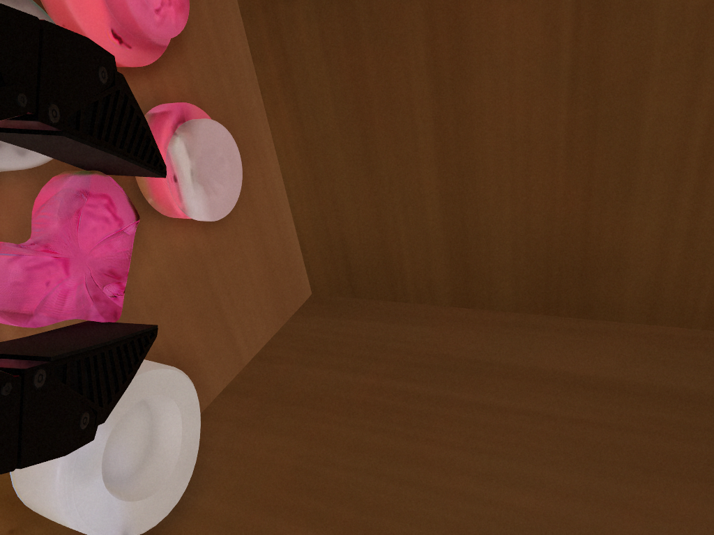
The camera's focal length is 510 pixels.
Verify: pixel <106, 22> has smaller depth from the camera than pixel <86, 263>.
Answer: no
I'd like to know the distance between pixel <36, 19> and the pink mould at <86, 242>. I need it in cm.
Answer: 8.8 cm
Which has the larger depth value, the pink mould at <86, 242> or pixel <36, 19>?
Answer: the pink mould at <86, 242>
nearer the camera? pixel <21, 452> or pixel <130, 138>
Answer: pixel <21, 452>
